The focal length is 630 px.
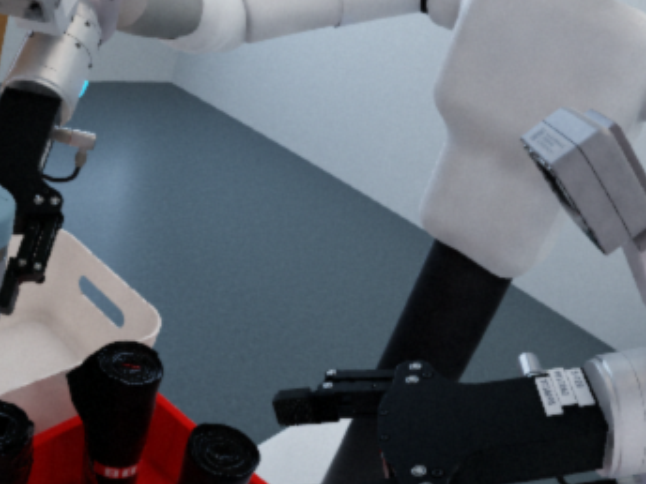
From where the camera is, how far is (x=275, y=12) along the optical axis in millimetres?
742

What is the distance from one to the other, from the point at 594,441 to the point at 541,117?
531 millimetres

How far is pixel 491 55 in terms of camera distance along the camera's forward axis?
71.3 cm

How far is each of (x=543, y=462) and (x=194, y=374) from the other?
1630 millimetres

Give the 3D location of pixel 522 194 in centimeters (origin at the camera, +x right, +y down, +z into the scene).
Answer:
(24.7, -5.9, 74.3)

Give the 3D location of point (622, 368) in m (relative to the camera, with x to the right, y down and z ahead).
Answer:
(0.126, 0.053, 0.239)

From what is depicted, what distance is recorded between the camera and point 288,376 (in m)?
1.92

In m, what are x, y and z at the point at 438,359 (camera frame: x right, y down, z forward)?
(0.168, 0.170, 0.888)

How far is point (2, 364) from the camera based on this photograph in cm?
55.4

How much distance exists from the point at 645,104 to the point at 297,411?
58.0 centimetres

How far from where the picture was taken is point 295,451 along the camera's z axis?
127.3cm

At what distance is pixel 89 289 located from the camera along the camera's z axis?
6.352 feet

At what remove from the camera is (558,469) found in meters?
0.24

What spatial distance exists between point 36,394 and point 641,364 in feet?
1.31

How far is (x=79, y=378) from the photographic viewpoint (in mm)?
380

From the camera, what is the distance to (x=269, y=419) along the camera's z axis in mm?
1717
